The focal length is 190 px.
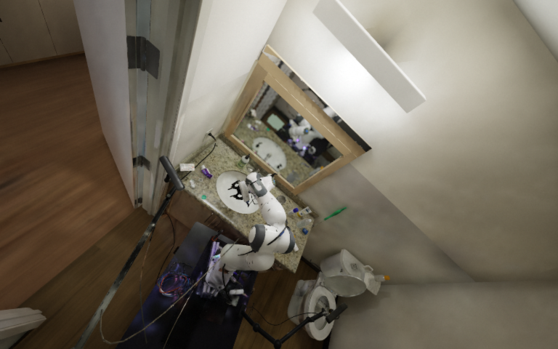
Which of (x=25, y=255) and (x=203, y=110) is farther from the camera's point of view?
(x=25, y=255)

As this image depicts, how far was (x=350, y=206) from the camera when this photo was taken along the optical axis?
5.277 feet

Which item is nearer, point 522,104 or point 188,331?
point 522,104

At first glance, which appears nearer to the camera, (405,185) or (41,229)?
(405,185)

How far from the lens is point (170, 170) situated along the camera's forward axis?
83.5 centimetres

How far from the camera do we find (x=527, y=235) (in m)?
1.16

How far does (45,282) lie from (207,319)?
126.7 centimetres

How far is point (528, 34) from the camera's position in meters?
0.70

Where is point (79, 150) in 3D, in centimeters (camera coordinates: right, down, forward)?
(-190.5, -22.6, 184.4)

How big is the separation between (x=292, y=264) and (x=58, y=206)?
78.35 inches

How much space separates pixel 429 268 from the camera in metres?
1.68

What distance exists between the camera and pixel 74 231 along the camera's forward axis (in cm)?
158.4

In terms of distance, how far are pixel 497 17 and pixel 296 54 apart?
0.79m

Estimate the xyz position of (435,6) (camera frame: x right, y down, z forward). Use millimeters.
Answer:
(609, -651, 750)

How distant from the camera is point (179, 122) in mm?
883

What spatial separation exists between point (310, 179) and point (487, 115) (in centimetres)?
102.8

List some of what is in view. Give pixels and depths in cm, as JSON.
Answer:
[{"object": "room door", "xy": [111, 27], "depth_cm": 69.8}]

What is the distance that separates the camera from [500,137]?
91.8 centimetres
